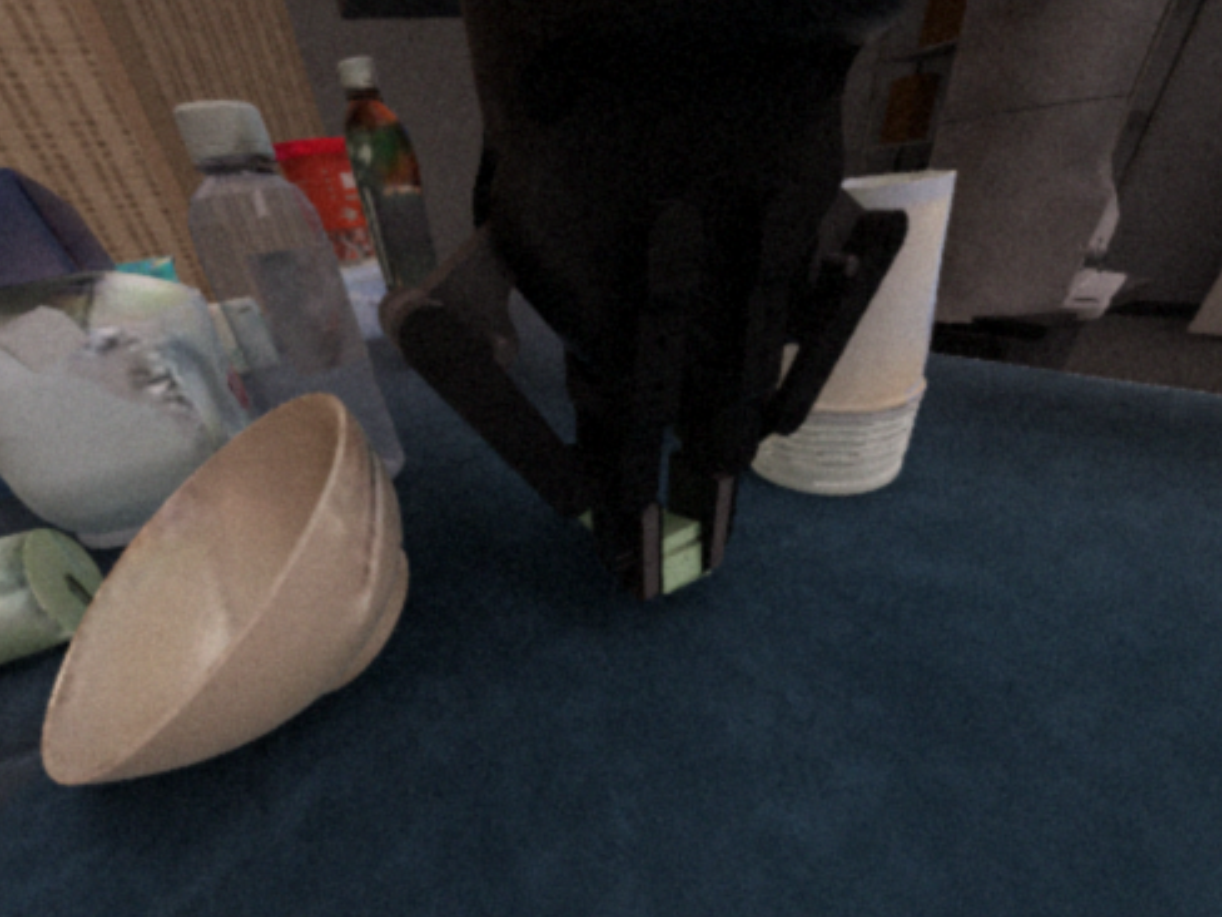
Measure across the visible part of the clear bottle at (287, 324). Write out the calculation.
Real size ≈ 5.4 cm
Endpoints: (240, 346), (347, 297)
Apparent size = sqrt((347 - 240)^2 + (346 - 297)^2) = 118 px
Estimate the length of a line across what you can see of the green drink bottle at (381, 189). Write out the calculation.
Real size ≈ 5.4 cm
Endpoints: (358, 195), (420, 180)
Apparent size = sqrt((420 - 358)^2 + (195 - 180)^2) = 64 px
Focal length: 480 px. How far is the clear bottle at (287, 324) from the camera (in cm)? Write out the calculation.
Distance = focal length * real size / apparent size = 480 * 5.4 / 118 = 22.0 cm
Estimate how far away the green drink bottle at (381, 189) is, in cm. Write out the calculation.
Distance = focal length * real size / apparent size = 480 * 5.4 / 64 = 40.5 cm
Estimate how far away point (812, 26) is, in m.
0.065
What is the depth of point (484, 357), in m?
0.087
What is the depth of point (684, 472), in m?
0.148
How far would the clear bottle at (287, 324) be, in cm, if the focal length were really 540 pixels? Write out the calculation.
Distance = focal length * real size / apparent size = 540 * 5.4 / 118 = 24.7 cm
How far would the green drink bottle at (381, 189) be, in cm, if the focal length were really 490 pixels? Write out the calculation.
Distance = focal length * real size / apparent size = 490 * 5.4 / 64 = 41.3 cm
